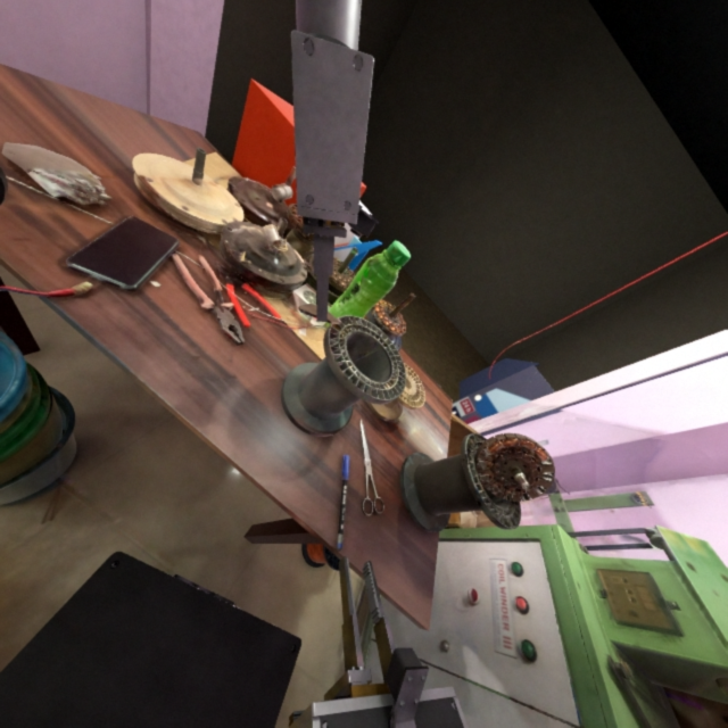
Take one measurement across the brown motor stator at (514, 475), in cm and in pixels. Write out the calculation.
Actual size ≈ 12.7 cm
Endpoints: (514, 433), (514, 501)
Apparent size = 501 - 433 = 68 px
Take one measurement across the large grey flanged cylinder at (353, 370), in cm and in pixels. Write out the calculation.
Actual size ≈ 23.1 cm
Endpoints: (297, 427), (387, 337)
Apparent size = √((387 - 297)² + (427 - 337)²) = 127 px
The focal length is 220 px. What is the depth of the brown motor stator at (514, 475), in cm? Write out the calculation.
Depth = focal length × actual size / apparent size = 220 × 12.7 / 68 = 41.1 cm
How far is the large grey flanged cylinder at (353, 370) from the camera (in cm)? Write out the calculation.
Depth = focal length × actual size / apparent size = 220 × 23.1 / 127 = 40.0 cm
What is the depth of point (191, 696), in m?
0.433
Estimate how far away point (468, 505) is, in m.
0.400
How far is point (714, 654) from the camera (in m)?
0.396
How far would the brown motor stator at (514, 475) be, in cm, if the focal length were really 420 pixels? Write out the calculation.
Depth = focal length × actual size / apparent size = 420 × 12.7 / 68 = 78.4 cm
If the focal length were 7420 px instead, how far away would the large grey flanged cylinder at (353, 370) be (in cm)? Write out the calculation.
Depth = focal length × actual size / apparent size = 7420 × 23.1 / 127 = 1349.6 cm
